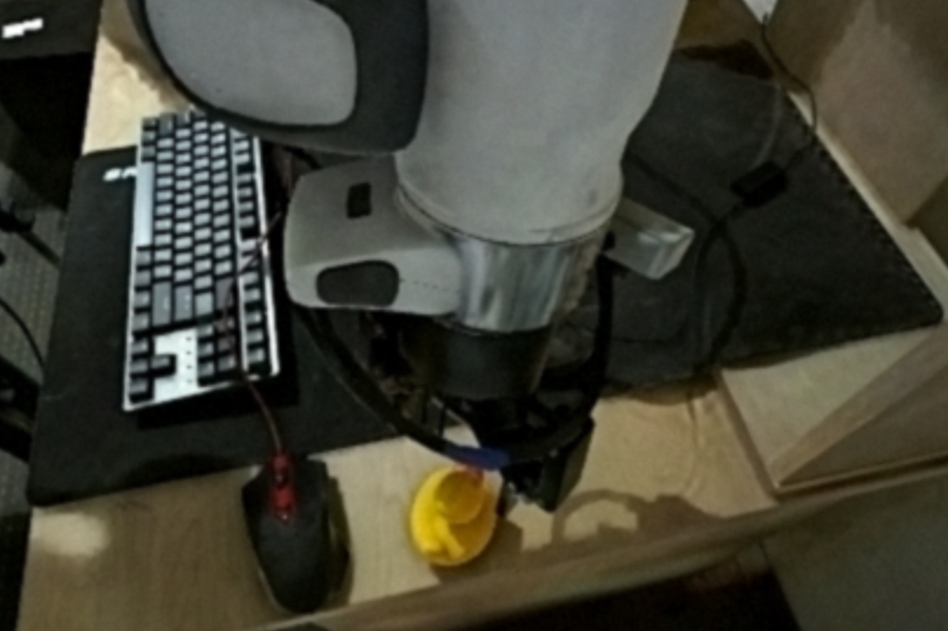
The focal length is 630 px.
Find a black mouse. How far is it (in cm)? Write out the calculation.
Position in the image: (285, 554)
Opposite edges: (276, 456), (314, 614)
Size in pixels = sqrt((314 - 276)^2 + (614 - 456)^2) = 163 px
Real size: about 12.1 cm
Distance = focal length * real size / size in pixels = 630 * 12.1 / 163 = 46.8 cm
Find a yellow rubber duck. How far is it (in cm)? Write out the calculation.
Position in the image: (449, 496)
Opposite edges: (415, 504), (494, 526)
Size in pixels = sqrt((494 - 415)^2 + (526 - 504)^2) = 82 px
Real size: about 6.1 cm
Distance = focal length * real size / size in pixels = 630 * 6.1 / 82 = 46.9 cm
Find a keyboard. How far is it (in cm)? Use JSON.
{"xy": [226, 209], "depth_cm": 60.4}
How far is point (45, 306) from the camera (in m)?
1.518
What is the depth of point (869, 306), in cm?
55.4
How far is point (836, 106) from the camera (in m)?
0.660
